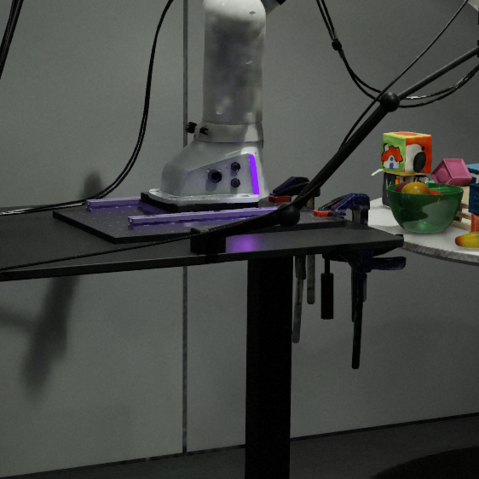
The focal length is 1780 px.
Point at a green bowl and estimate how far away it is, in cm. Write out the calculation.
Location: (424, 212)
Edge pixels: (391, 207), (458, 207)
Size in the image = 458 - 391 = 67 px
Real size ~ 13.1 cm
Distance = focal length * real size / size in the image = 1780 * 13.1 / 67 = 348.0 cm
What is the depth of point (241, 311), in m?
4.467
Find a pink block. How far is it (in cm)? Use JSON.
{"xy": [461, 176], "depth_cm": 375.3}
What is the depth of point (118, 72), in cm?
420.1
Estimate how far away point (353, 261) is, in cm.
332.8
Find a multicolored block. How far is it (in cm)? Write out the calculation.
Location: (409, 152)
Edge pixels: (381, 153), (432, 153)
Size in the image = 432 - 381 = 51 px
Real size ~ 10.7 cm
Distance = focal length * real size / size in the image = 1780 * 10.7 / 51 = 373.5 cm
